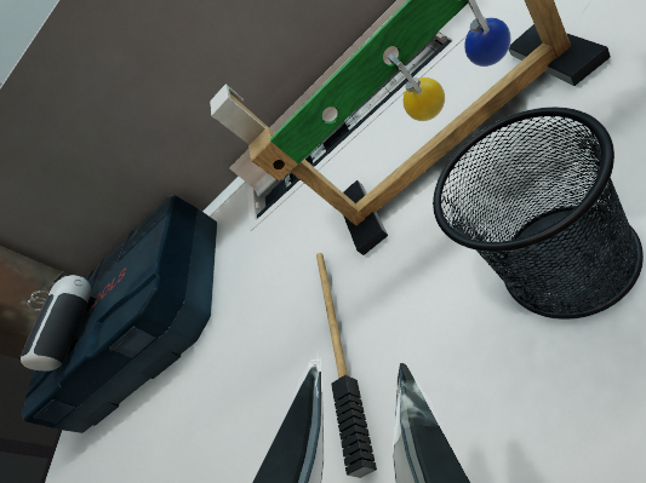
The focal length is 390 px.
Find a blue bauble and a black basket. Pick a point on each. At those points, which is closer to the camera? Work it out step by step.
Blue bauble: at (489, 51), depth ≈ 29.2 cm
Black basket: at (543, 235), depth ≈ 17.8 cm
Depths: 17.8 < 29.2
Answer: black basket
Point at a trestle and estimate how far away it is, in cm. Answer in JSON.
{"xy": [549, 47], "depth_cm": 34.4}
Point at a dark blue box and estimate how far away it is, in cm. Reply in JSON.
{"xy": [112, 358], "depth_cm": 52.9}
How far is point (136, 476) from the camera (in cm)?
47.4
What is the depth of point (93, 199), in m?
0.669
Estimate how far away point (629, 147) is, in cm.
27.7
